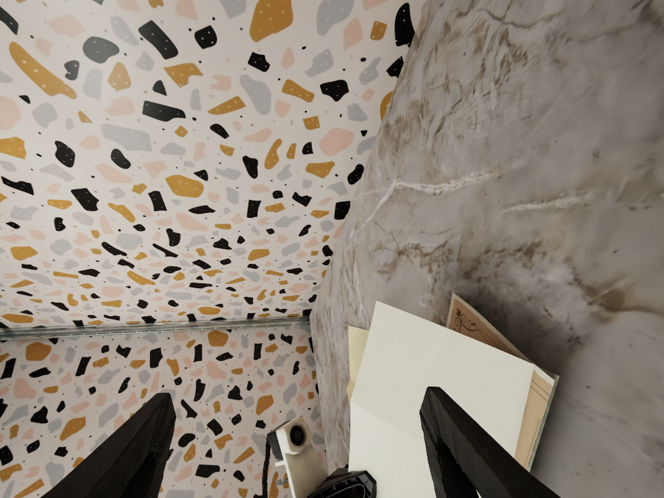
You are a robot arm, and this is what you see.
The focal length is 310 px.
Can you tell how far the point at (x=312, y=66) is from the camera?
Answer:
approximately 44.0 cm
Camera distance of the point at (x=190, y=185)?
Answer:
approximately 57.1 cm
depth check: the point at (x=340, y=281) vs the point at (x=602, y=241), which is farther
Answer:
the point at (x=340, y=281)
